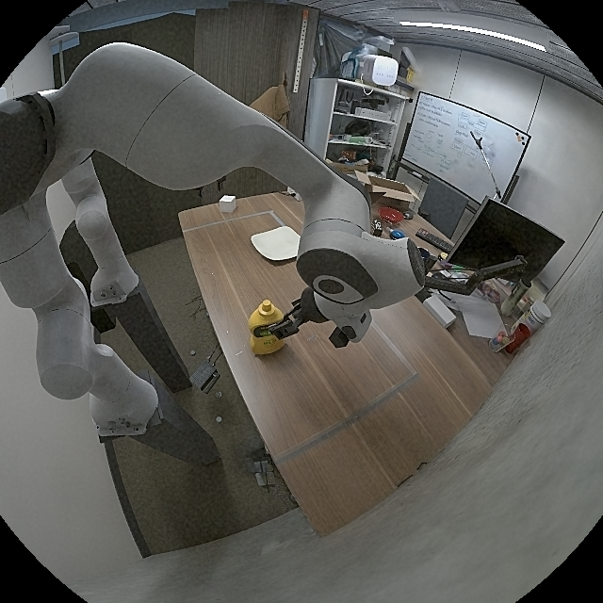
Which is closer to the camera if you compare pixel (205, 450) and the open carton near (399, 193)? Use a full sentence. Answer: Looking at pixel (205, 450) and the open carton near (399, 193), the camera sits closer to pixel (205, 450).
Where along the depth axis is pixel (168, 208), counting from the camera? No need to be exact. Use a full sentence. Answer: Measured from the camera, pixel (168, 208) is 217 cm away.
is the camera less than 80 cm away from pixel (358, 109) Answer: no
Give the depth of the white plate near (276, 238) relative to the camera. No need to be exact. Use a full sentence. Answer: Measured from the camera, the white plate near (276, 238) is 109 cm away.
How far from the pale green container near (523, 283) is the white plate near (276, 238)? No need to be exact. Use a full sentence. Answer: The distance from the white plate near (276, 238) to the pale green container near (523, 283) is 119 cm.
